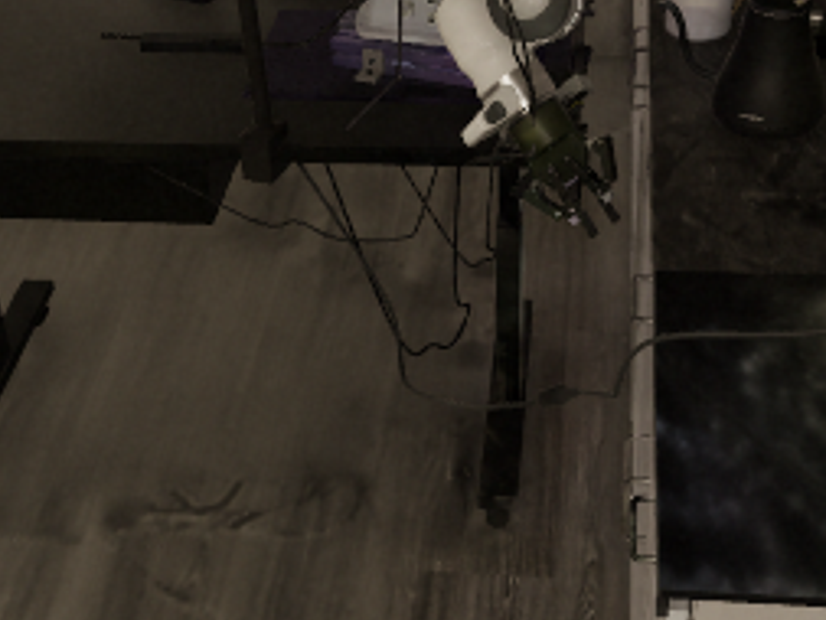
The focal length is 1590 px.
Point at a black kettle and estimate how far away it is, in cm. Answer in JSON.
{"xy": [746, 93], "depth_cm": 202.6}
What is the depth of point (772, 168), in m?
1.999
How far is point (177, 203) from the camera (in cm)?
248.1
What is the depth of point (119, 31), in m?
2.652
